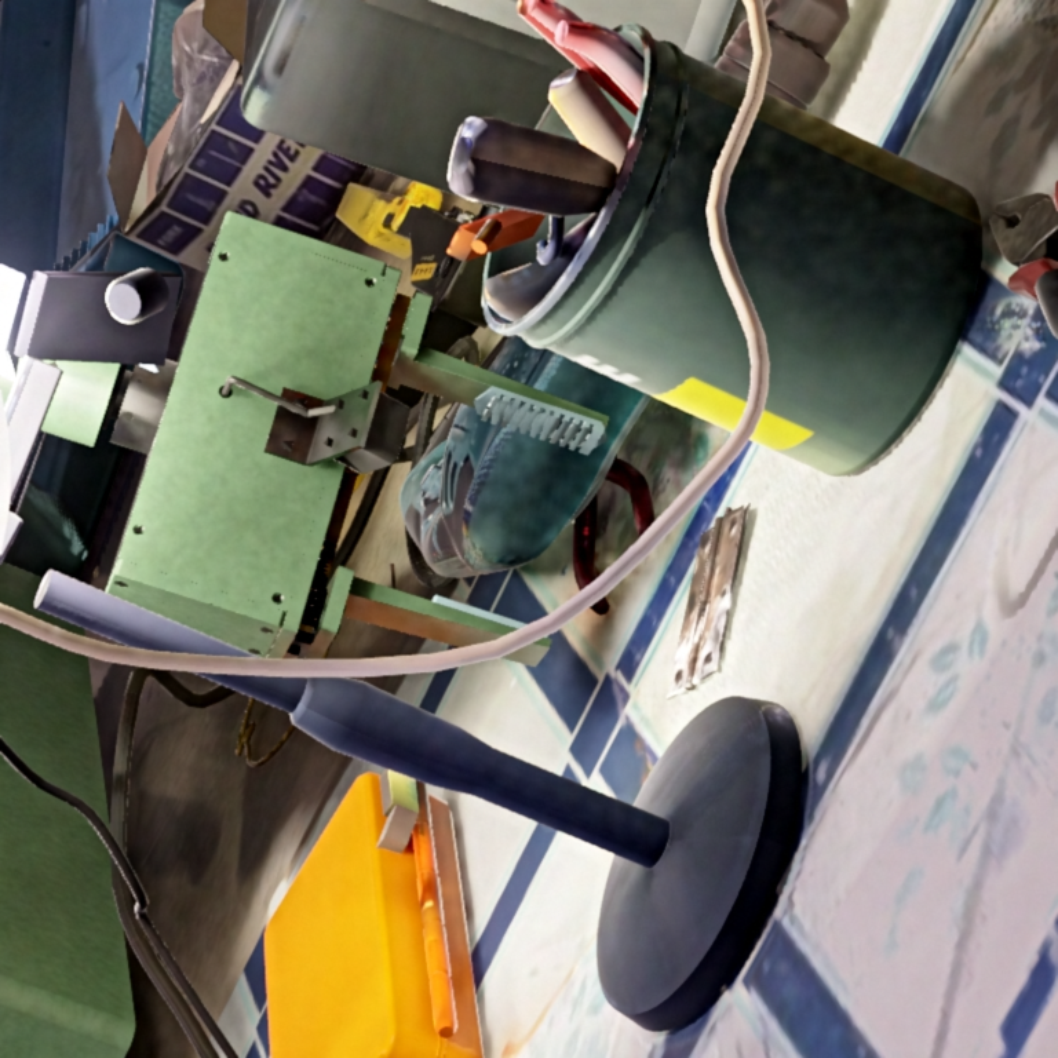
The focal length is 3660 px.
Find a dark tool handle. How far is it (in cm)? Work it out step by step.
Position in the image: (573, 179)
Edges: (522, 210), (542, 130)
Span in pixels = sqrt((542 - 522)^2 + (210 - 130)^2) = 82 px
True span ≈ 2.7 cm
Distance from the camera = focal length * true span / span in pixels = 3660 * 2.7 / 82 = 120.5 cm
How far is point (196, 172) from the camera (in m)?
2.140
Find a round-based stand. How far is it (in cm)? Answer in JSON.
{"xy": [677, 959], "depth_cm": 127.0}
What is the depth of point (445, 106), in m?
1.650
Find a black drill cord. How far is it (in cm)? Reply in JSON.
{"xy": [124, 761], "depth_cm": 170.8}
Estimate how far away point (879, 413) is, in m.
1.300
